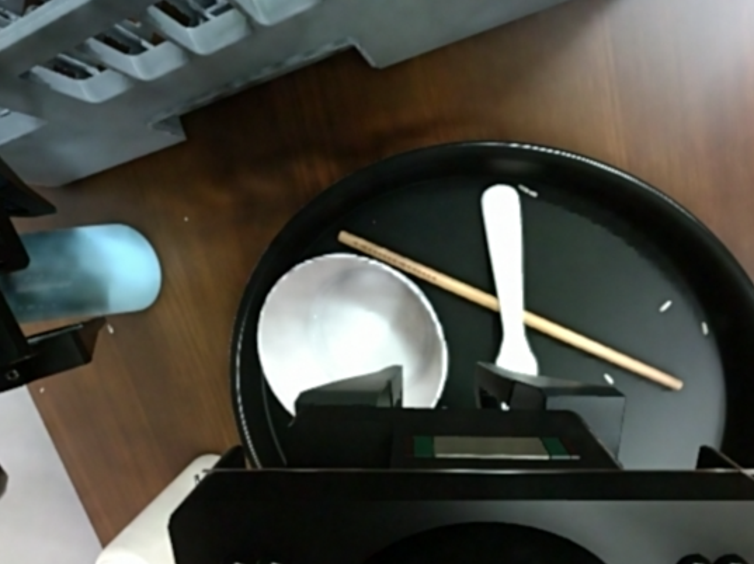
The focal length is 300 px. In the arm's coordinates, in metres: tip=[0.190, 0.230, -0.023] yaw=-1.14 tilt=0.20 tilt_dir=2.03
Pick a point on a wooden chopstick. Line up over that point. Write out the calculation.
Wooden chopstick: at (445, 282)
Where the gripper would land: (453, 337)
Offset right in the image ≈ -0.005 m
Offset up in the image ≈ 0.041 m
Image right, in the arm's axes = (cos(yaw), sin(yaw)) = (cos(-1.14), sin(-1.14)) = (0.418, -0.909)
Image up, in the arm's axes = (-sin(yaw), cos(yaw)) = (0.909, 0.418)
Move = offset right * image right + offset up * image up = -0.005 * (0.418, -0.909) + 0.041 * (0.909, 0.418) = (0.035, 0.022) m
New position = tip + move = (0.190, 0.230) + (0.035, 0.022) = (0.225, 0.252) m
Length of the move = sqrt(0.035^2 + 0.022^2) = 0.041 m
Lined up already (within 0.02 m)? 0.041 >= 0.02, so no
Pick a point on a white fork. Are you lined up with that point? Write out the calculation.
White fork: at (499, 240)
Where the gripper would land: (453, 337)
Offset right in the image ≈ 0.027 m
Offset up in the image ≈ 0.069 m
Image right, in the arm's axes = (cos(yaw), sin(yaw)) = (cos(-1.14), sin(-1.14)) = (0.418, -0.909)
Image up, in the arm's axes = (-sin(yaw), cos(yaw)) = (0.909, 0.418)
Move = offset right * image right + offset up * image up = 0.027 * (0.418, -0.909) + 0.069 * (0.909, 0.418) = (0.074, 0.004) m
New position = tip + move = (0.190, 0.230) + (0.074, 0.004) = (0.264, 0.234) m
Length of the move = sqrt(0.074^2 + 0.004^2) = 0.074 m
Lined up (within 0.02 m)? 0.074 >= 0.02, so no
